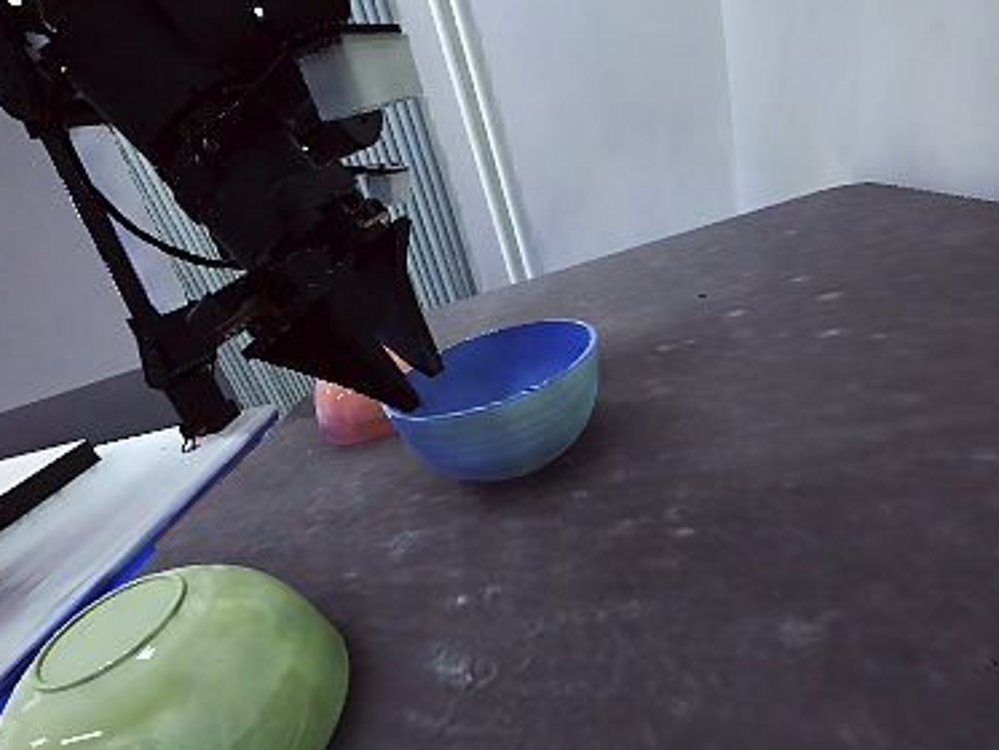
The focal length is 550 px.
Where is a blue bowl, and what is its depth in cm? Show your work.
Position in the image: (523, 400)
Opposite edges: (404, 437), (597, 373)
Apparent span = sqrt((597 - 404)**2 + (437 - 373)**2) = 203 px
Physical span ~ 12.3 cm
Distance = focal length * physical span / apparent span = 550 * 12.3 / 203 = 33.3 cm
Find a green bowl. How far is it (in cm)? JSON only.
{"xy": [151, 692], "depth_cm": 19.9}
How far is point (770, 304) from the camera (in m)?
0.490
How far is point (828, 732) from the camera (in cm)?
17.5
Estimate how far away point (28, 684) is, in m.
0.215
